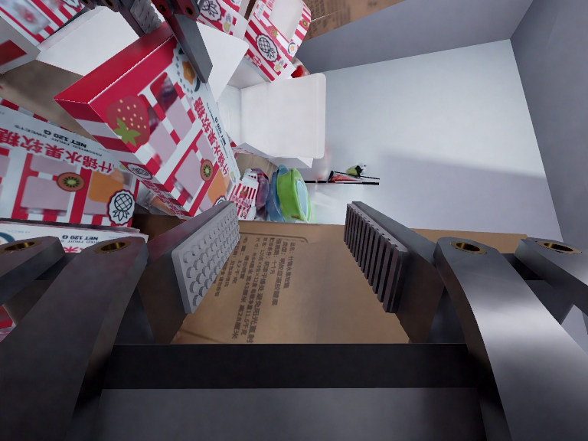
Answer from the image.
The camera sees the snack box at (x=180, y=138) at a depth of 7.3 inches.
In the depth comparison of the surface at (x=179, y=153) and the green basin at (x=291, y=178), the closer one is the surface at (x=179, y=153).
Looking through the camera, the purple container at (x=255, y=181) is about 33.8 inches away.
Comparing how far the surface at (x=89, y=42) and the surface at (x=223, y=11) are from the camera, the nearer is the surface at (x=89, y=42).
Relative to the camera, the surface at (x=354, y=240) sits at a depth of 3.5 inches.
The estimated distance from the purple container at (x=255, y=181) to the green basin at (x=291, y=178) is 6.6 inches.
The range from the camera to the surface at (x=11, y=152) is 8.9 inches.
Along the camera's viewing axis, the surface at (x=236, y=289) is 12.4 inches out.
